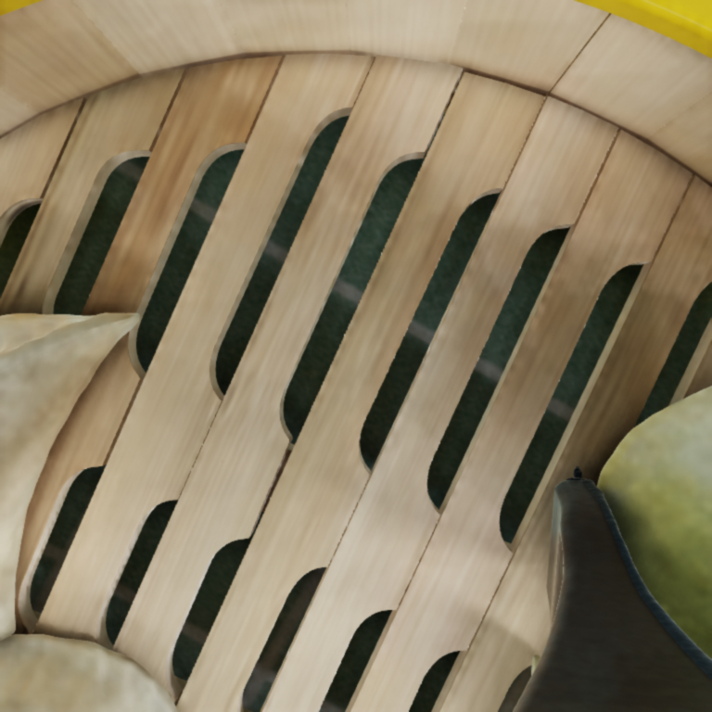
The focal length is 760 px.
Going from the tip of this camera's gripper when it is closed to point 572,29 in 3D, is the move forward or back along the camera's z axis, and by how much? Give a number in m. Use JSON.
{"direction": "back", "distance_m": 0.020}

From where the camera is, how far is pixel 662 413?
4.37 inches

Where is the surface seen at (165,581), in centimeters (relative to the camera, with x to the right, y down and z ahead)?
(-3.3, 3.9, 13.0)

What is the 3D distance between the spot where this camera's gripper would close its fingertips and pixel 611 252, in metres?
0.044

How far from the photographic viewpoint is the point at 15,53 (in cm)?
10.5

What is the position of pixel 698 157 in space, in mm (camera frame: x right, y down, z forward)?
(53, -31, 118)

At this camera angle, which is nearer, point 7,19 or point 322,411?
point 7,19

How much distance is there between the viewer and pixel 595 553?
0.092 m

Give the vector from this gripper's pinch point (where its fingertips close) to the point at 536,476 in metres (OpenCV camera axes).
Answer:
(-0.012, -0.002, 0.033)

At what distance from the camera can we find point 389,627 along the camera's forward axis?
0.129 m

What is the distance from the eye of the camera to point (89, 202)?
0.424 ft

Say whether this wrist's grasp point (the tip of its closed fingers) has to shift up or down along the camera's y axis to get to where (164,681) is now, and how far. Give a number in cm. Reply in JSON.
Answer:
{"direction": "down", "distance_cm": 3.0}

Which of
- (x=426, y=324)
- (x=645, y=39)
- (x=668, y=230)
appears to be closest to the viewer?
(x=645, y=39)

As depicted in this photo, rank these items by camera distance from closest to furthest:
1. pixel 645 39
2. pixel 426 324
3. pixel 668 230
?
pixel 645 39 < pixel 668 230 < pixel 426 324

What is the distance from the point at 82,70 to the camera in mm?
117

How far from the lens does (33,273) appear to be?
0.422ft

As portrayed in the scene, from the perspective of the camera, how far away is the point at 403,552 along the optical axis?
0.128 m

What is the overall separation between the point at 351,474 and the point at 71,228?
2.47 inches

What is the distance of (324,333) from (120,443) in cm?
4.6

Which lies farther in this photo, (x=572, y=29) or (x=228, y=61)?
(x=228, y=61)

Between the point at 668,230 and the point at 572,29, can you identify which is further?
the point at 668,230

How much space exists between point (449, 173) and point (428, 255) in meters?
0.014

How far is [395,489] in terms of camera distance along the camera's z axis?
12.7cm

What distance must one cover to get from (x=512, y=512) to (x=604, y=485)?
44mm

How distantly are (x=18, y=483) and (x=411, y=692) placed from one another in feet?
0.242

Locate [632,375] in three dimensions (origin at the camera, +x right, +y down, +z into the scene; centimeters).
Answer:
(4.6, 0.3, 12.5)

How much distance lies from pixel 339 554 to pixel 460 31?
0.085 m
